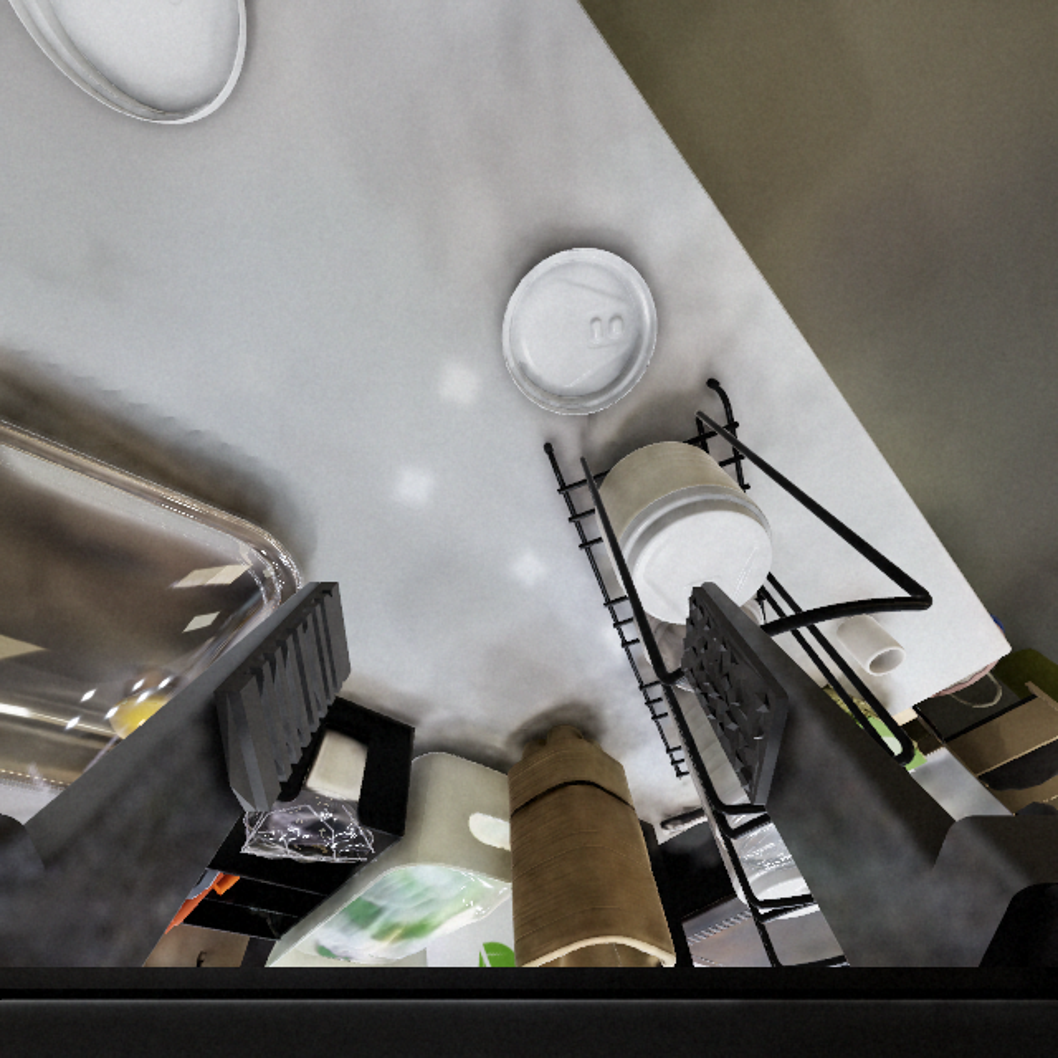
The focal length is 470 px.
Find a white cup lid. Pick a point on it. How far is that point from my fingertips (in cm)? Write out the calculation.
Where the fingertips would meet: at (511, 629), depth ≈ 11.0 cm
White cup lid: at (587, 349), depth ≈ 29.8 cm
Forward = object depth - fingertip depth = 29.8 - 11.0 = 18.8 cm
Right of the fingertips ≈ 4.1 cm
Down from the fingertips ≈ -13.8 cm
Distance = sqrt(forward^2 + right^2 + down^2) = sqrt(18.8^2 + 4.1^2 + (-13.8)^2) = 23.7 cm
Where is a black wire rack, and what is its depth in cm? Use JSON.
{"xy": [908, 582], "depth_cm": 14.6}
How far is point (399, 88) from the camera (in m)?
0.23
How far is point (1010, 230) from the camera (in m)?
1.23
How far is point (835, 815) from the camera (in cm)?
6.0
